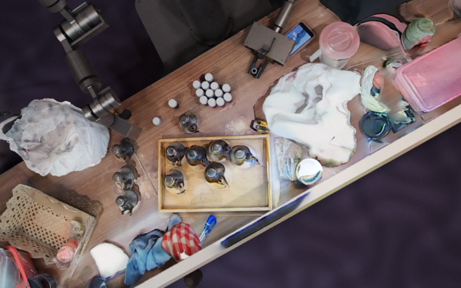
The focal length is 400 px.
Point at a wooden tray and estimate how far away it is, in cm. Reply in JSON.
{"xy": [253, 197], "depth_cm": 133.1}
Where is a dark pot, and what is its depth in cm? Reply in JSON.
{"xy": [125, 204], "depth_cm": 133.9}
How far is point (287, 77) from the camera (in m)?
1.324
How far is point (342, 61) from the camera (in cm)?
124.2
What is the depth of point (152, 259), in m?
1.286
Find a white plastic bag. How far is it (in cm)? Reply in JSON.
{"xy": [307, 101], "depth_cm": 134.2}
